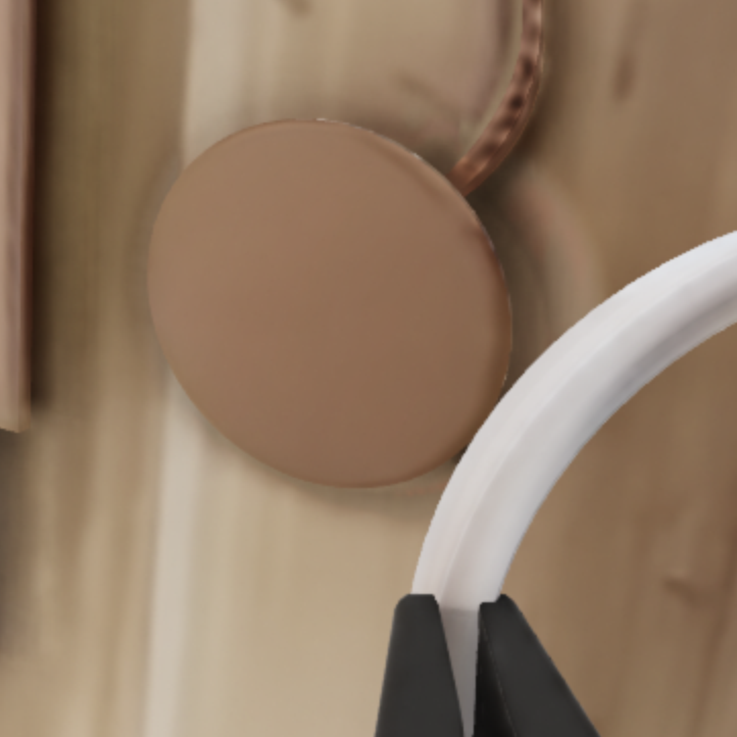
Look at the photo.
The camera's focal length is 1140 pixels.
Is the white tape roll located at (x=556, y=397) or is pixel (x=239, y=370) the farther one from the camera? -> pixel (x=239, y=370)
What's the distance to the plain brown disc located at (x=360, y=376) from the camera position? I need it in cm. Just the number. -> 22.3
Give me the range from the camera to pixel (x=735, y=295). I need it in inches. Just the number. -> 3.8
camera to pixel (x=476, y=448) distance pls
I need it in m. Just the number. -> 0.107
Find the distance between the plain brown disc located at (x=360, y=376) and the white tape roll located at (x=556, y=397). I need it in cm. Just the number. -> 12.8
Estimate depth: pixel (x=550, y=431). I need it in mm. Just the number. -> 97
